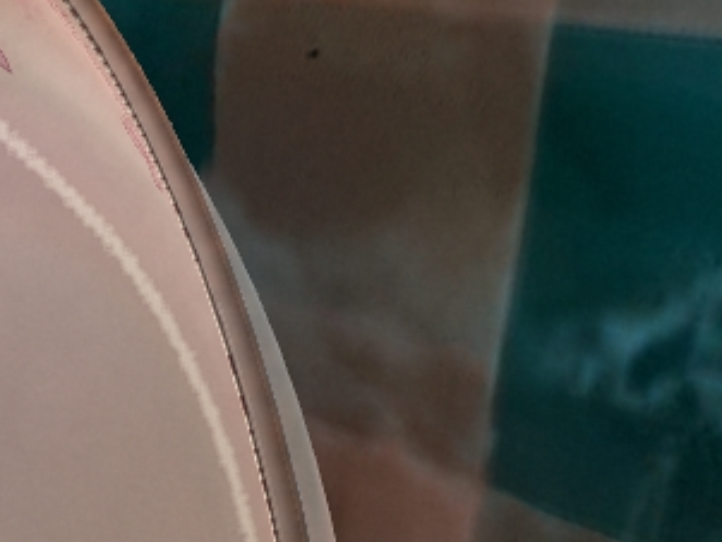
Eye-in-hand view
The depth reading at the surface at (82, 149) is 15.3 cm.
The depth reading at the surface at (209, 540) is 14.7 cm.
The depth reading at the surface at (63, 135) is 15.5 cm.
